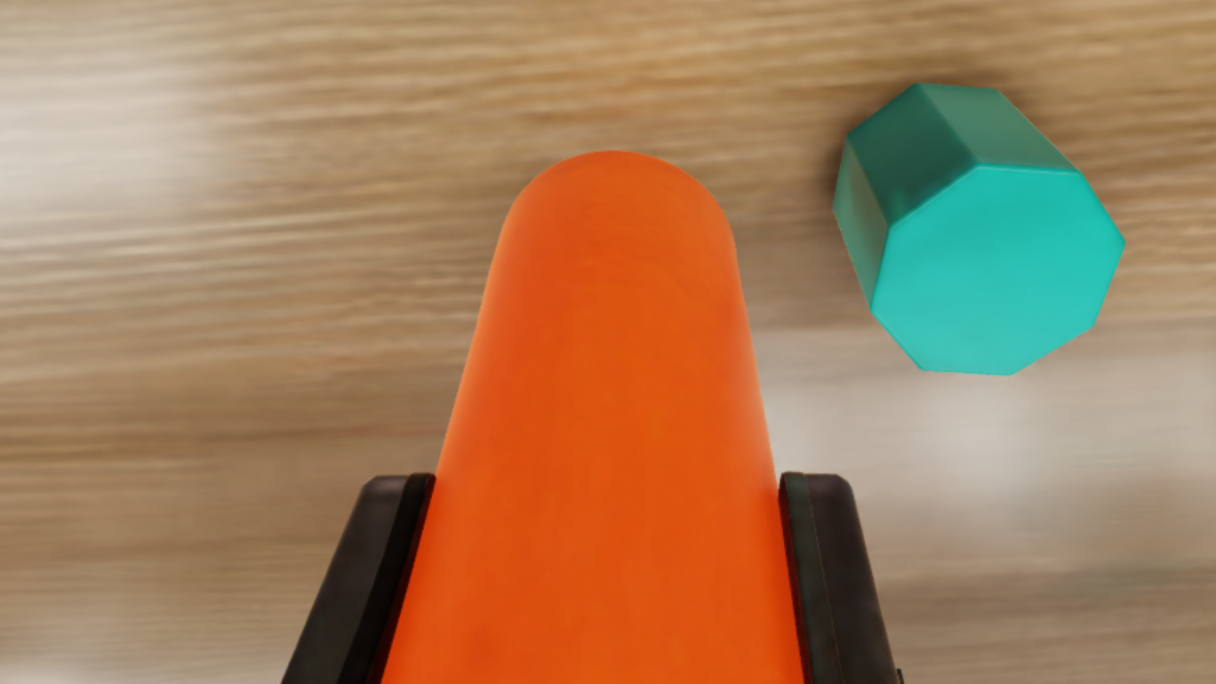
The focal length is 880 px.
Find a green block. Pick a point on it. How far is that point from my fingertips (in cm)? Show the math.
Where the fingertips would meet: pixel (613, 535), depth ~ 8.7 cm
Green block: pixel (1016, 263), depth ~ 13.8 cm
Forward = object depth - fingertip depth = 13.8 - 8.7 = 5.1 cm
Right of the fingertips ~ 5.9 cm
Down from the fingertips ~ -3.0 cm
Distance = sqrt(forward**2 + right**2 + down**2) = sqrt(5.1**2 + 5.9**2 + (-3.0)**2) = 8.4 cm
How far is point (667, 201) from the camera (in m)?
0.113
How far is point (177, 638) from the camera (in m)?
0.245
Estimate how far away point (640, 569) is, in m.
0.063
